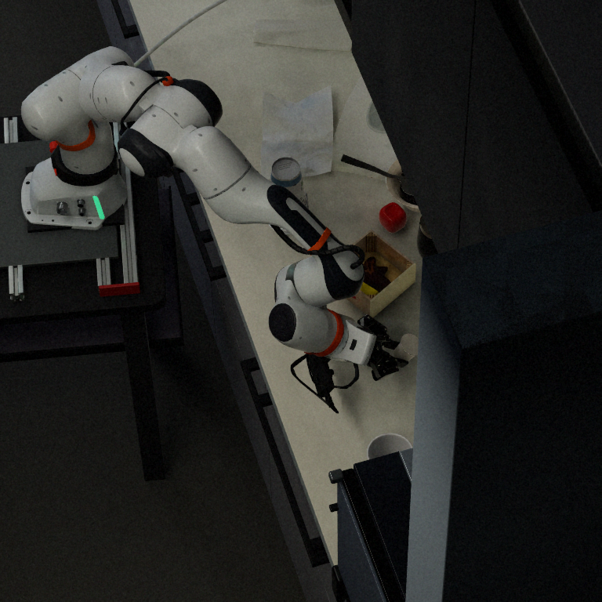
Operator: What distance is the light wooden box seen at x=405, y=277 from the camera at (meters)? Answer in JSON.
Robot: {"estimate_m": 4.54}
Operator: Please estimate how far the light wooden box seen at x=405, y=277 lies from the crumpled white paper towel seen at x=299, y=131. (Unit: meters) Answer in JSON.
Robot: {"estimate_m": 0.48}
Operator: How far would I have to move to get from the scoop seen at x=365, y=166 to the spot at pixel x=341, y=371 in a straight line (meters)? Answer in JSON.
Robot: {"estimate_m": 0.47}
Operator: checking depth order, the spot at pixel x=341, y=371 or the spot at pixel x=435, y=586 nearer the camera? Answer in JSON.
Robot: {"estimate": "spot at pixel x=435, y=586"}
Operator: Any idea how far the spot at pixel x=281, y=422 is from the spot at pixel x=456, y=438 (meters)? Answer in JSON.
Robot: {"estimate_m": 1.69}
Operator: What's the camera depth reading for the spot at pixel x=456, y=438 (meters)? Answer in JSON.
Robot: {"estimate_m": 2.74}
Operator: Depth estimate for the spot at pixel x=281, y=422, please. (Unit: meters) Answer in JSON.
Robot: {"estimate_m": 4.41}
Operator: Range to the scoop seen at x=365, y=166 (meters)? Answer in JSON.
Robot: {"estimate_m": 4.67}
